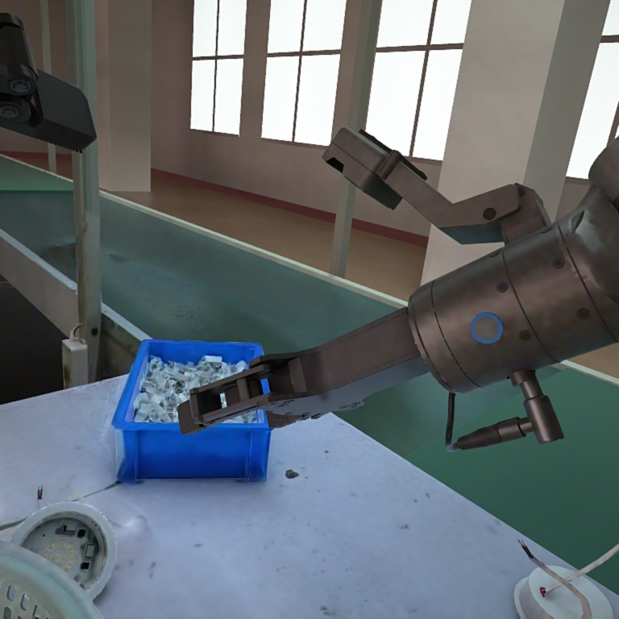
quick q: the white lamp housing at 583,600 under 10 cm from the cam?
Nope.
Camera-to-point 17,30 range (cm)? A rough figure will do.
13 cm.
How far is point 285,445 from me, looking through this camera (cm)? A rough figure will do.
57 cm.
Let me know the depth of point 500,386. I need it in cm. A rough figure will do.
92 cm.
Looking at this photo, what's the depth of point 535,295 (cm)? A rough figure will do.
21 cm.
distance from camera to point 549,475 (cm)? A rough figure will do.
66 cm.
For this image, is point 591,471 less than 38 cm away from the camera?
Nope.
Checking: how far is the white lamp housing at 583,600 from point 549,475 (cm)? A rough figure will do.
38 cm.
